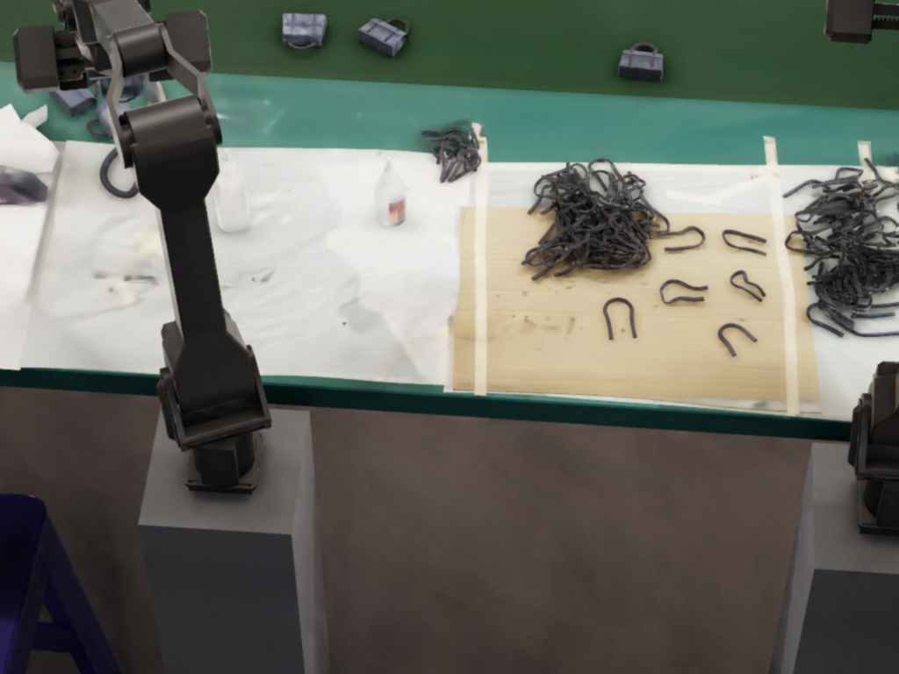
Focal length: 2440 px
- Does the doll purse at pixel (x=309, y=28) stretch wider than 0.03 meters? (Y/N)
- Y
- What's the camera depth reading for the doll purse at pixel (x=309, y=28)?
- 2.59 meters
- Range to the white bottle at pixel (x=232, y=216)?
- 2.41 meters
